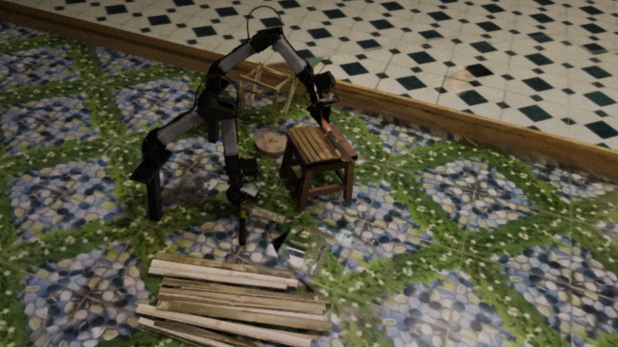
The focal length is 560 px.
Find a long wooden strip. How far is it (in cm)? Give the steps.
Pixel: (189, 309)
Edges: (157, 304), (332, 327)
Size in pixels = sqrt((332 - 157)^2 + (327 - 304)^2) = 177 px
Actual size ≈ 64.5 cm
Depth = focal length * actual size / size in pixels = 560 * 64.5 / 177 = 204.1 cm
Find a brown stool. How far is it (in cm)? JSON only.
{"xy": [310, 171], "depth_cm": 240.9}
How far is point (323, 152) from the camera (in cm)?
241.6
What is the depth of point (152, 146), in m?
2.153
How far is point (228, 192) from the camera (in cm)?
233.6
